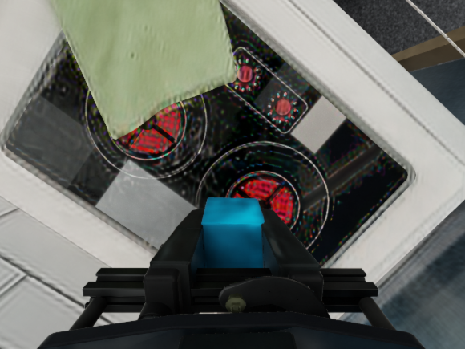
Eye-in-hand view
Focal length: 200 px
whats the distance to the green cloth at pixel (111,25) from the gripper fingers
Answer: 15.5 centimetres
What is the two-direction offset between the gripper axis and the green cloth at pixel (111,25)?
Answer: 8.3 centimetres left; 12.3 centimetres up
